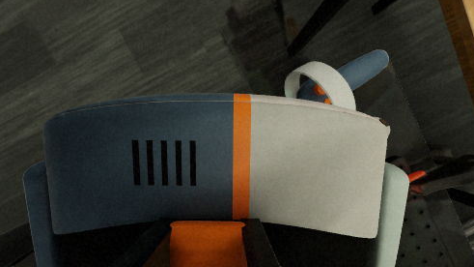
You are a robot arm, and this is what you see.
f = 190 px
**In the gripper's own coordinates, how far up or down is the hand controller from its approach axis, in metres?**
0.095 m up

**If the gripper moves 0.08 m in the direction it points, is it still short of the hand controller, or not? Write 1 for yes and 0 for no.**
1

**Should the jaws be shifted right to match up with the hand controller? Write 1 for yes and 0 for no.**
1

